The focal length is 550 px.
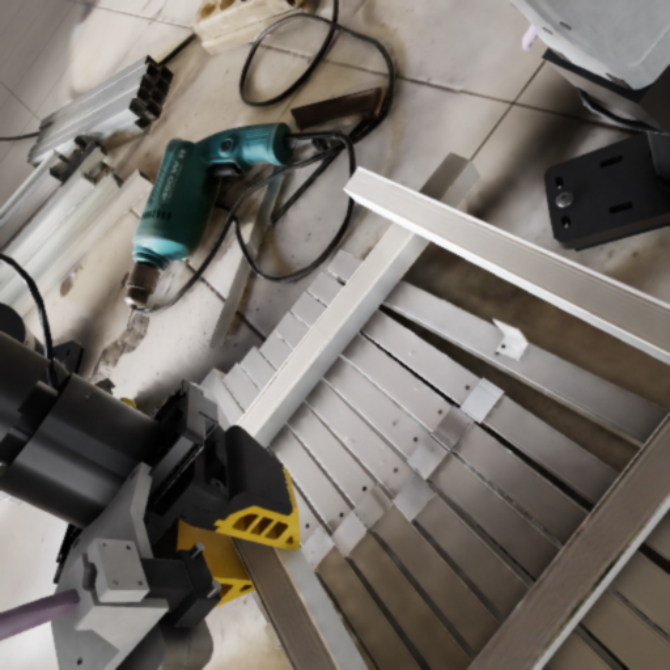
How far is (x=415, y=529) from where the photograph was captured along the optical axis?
0.36 meters

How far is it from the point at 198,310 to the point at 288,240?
5.36 inches

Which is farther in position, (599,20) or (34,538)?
(34,538)

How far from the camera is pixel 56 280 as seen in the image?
2.863 ft

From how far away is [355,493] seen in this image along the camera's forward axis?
0.40 m

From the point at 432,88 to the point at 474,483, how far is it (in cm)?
39.4

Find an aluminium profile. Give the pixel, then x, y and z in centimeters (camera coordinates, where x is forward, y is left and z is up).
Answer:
[42,279], at (86.2, 45.6, 8.7)

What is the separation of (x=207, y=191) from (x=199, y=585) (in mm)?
550

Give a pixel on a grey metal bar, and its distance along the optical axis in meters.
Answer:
(562, 454), 0.326 meters

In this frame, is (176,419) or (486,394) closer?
(176,419)

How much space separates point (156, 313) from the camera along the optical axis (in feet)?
2.22

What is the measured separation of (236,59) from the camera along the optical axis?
32.31 inches

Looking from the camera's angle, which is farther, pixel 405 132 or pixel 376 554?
pixel 405 132

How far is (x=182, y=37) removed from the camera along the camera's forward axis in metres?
0.97

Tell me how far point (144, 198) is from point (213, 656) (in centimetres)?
62.1

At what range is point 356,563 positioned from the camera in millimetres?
374

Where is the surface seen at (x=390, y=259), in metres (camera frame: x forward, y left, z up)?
(0.433, -0.044, 0.059)

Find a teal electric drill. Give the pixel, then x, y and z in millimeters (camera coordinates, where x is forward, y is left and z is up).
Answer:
[156, 238], at (636, 206, 111)

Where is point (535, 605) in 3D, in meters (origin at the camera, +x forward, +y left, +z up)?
(0.283, -0.103, -0.138)

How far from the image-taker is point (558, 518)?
1.030 ft
